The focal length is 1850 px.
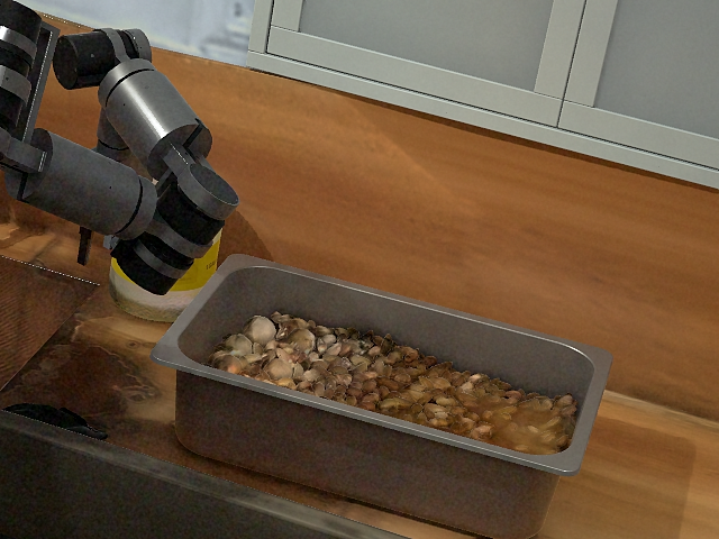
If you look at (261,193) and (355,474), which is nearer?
(355,474)

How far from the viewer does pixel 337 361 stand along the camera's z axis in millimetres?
2416

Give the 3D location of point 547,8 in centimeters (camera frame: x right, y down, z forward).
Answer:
(24.6, -34.1, 241.4)

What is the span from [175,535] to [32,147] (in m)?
0.514

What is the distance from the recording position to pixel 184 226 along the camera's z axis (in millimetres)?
2092

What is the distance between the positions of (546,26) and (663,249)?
1.135 feet

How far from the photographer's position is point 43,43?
1.991 metres

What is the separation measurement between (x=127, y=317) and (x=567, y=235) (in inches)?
24.46

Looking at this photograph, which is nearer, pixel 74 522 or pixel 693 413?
pixel 74 522

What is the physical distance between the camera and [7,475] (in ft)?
7.299

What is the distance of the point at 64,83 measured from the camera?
222.2cm

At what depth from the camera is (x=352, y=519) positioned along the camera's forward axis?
2221 mm

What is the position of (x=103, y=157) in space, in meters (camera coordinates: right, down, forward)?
(-0.281, -0.123, 2.030)

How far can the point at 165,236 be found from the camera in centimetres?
209.4

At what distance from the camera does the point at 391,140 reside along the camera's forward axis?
2.553 m

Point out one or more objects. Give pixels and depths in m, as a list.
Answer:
- large metal tray (363, 446): 2.202 m

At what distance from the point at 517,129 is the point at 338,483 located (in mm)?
563

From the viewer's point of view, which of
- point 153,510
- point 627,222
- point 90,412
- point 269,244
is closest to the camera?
point 153,510
